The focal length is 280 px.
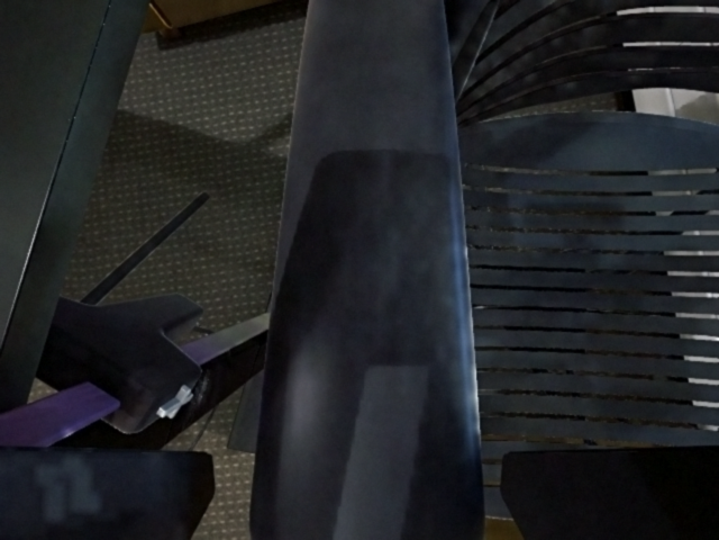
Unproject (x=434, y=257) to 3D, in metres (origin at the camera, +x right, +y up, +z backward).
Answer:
(0.018, 0.003, -0.068)

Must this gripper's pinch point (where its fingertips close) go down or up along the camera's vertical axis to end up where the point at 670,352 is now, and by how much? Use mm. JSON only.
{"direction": "down", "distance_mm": 49}

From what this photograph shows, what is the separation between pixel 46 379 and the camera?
11.8cm

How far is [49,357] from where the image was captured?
11.8 centimetres

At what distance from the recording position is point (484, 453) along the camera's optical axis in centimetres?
32.7

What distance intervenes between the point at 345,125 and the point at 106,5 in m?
0.089

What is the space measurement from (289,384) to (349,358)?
1.5cm

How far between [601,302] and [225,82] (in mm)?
1067

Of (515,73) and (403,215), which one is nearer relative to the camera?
(403,215)

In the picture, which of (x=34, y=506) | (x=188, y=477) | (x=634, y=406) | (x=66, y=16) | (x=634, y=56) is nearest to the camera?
(x=34, y=506)

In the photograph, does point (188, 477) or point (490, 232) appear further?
point (490, 232)

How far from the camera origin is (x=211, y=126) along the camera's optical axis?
0.853m

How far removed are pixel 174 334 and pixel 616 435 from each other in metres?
0.474

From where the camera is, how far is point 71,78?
0.293 ft

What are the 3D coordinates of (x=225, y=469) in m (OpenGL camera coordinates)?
(-0.384, -0.571, -0.805)

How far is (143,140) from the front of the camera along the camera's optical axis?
86.1cm

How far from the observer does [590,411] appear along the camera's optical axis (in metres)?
0.338

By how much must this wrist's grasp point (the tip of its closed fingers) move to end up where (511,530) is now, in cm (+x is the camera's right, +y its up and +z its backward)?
(22.2, -32.8, -33.8)

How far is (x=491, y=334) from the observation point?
0.350 metres

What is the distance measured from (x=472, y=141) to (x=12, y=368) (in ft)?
1.327

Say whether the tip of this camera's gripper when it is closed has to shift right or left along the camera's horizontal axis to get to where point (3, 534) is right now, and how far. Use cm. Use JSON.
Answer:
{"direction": "left", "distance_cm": 3.8}

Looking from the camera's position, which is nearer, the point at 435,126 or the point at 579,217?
the point at 435,126

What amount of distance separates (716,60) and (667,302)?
10.11 inches

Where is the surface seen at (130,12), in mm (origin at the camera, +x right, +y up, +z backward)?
(-81, 91, -100)

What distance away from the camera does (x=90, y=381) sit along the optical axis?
0.118 meters

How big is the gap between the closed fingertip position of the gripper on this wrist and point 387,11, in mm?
137

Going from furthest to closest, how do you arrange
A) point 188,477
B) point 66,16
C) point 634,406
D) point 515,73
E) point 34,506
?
point 634,406 > point 515,73 > point 66,16 > point 188,477 > point 34,506
